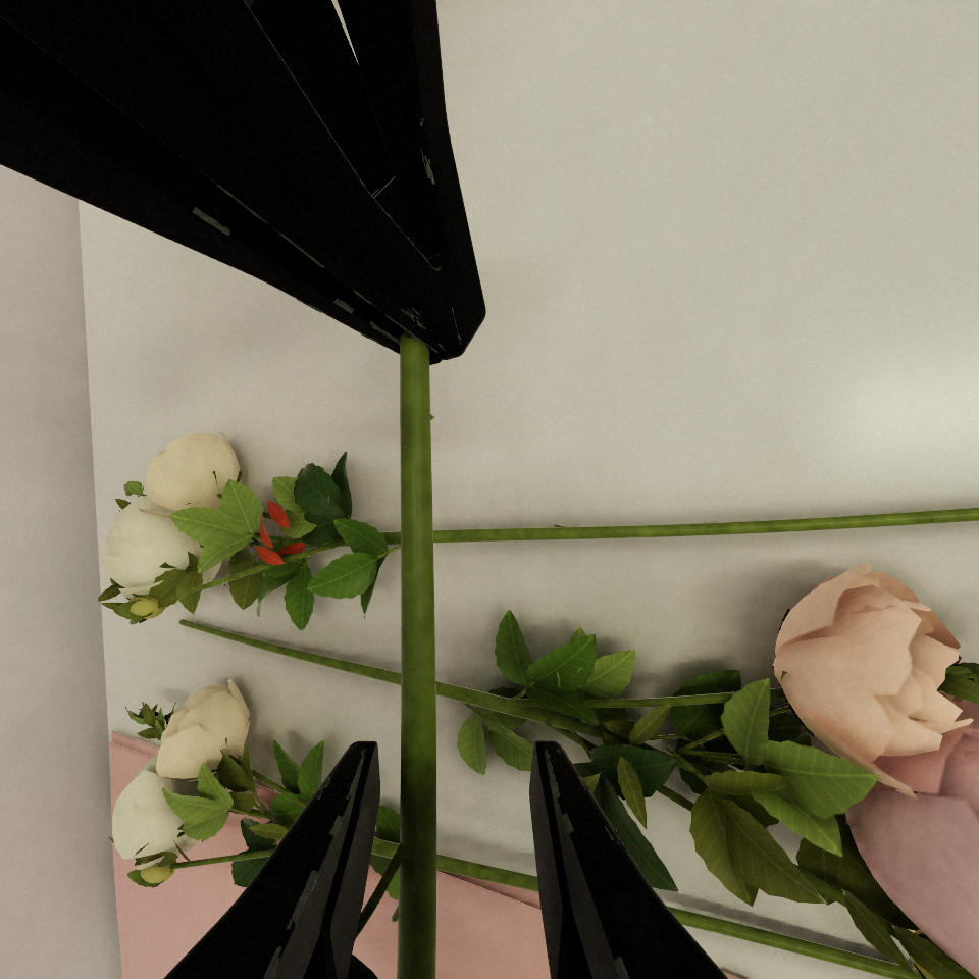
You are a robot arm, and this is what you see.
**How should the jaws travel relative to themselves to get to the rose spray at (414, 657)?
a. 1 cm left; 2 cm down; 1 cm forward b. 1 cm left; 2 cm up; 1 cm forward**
b

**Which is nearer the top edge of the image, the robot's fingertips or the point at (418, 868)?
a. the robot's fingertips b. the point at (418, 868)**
a

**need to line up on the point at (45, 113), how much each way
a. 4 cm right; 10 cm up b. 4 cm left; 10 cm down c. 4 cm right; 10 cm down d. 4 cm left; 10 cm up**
d

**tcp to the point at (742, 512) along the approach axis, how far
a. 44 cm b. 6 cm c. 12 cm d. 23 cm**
c

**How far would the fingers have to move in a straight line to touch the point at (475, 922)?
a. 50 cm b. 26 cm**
b

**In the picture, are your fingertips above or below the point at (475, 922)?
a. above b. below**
a

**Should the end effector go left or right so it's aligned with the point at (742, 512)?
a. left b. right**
b

